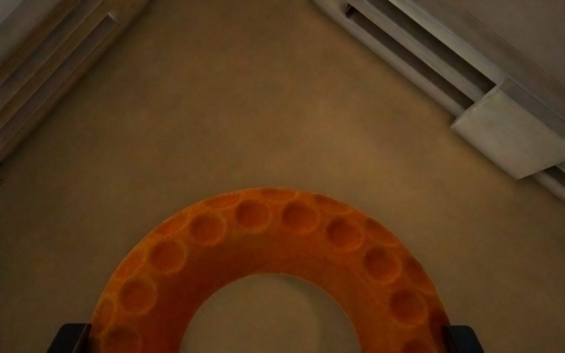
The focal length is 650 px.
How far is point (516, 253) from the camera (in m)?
0.236
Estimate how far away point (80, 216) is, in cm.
23.2
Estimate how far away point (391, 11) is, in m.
0.216
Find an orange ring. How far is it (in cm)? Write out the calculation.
Pixel: (309, 251)
Edges: (115, 270), (425, 270)
Span in pixels = 425 − 115 = 310 px
True span ≈ 7.6 cm
Distance from the camera = focal length × true span ÷ span in pixels = 650 × 7.6 ÷ 310 = 15.9 cm
